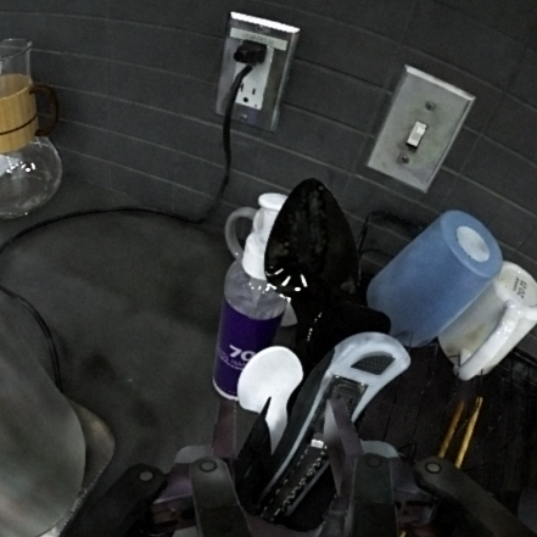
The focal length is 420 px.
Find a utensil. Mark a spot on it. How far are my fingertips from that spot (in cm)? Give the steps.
Where the fingertips would meet: at (281, 418), depth ≈ 16.9 cm
Utensil: at (318, 283), depth ≈ 25.0 cm
Ahead = object depth - fingertip depth = 25.0 - 16.9 = 8.1 cm
Right of the fingertips ≈ 2.9 cm
Down from the fingertips ≈ -6.1 cm
Straight-line distance = √(ahead² + right² + down²) = √(8.1² + 2.9² + (-6.1)²) = 10.5 cm
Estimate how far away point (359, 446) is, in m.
0.133
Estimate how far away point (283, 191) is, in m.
0.449
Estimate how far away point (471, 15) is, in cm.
24.6
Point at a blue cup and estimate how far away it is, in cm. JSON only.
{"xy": [446, 268], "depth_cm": 31.6}
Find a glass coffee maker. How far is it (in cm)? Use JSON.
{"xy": [16, 143], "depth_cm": 41.8}
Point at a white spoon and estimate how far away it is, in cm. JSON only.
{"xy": [281, 380], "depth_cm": 22.9}
